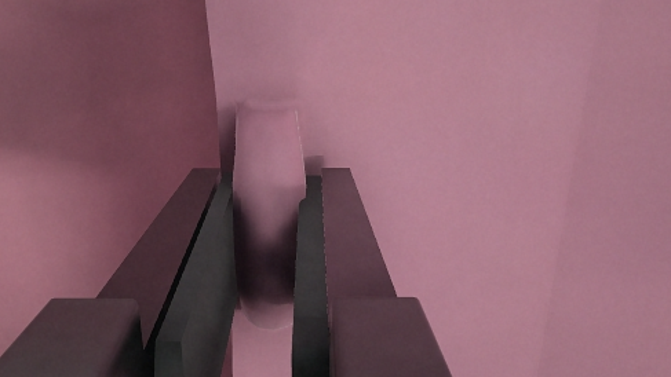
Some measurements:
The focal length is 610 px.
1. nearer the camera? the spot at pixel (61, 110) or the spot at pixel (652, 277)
spot at pixel (61, 110)
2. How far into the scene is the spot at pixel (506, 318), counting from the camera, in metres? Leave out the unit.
0.134
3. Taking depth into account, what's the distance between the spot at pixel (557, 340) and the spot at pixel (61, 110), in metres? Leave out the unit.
0.120
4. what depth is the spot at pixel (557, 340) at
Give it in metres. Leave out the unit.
0.146
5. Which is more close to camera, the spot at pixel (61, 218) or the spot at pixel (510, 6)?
spot at pixel (510, 6)
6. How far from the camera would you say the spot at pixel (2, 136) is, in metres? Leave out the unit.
0.117
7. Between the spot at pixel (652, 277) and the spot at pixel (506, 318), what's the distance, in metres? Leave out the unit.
0.039
